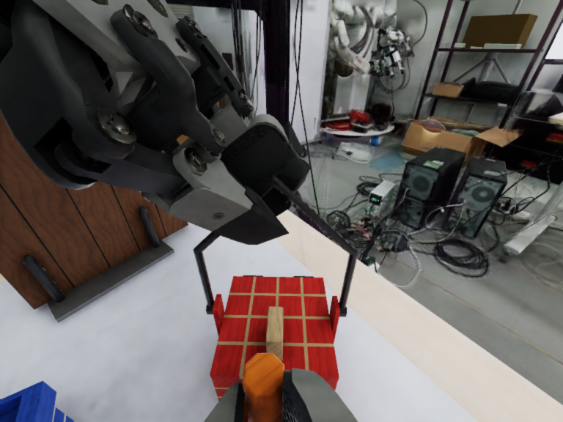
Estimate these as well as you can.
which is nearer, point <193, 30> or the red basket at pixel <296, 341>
Point <193, 30>
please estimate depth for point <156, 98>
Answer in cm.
About 6.7 cm
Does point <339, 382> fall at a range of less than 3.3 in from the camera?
No
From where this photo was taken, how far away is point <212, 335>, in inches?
About 8.7 in
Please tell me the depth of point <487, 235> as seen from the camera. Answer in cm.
About 132.6 cm
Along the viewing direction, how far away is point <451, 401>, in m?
About 0.179 m
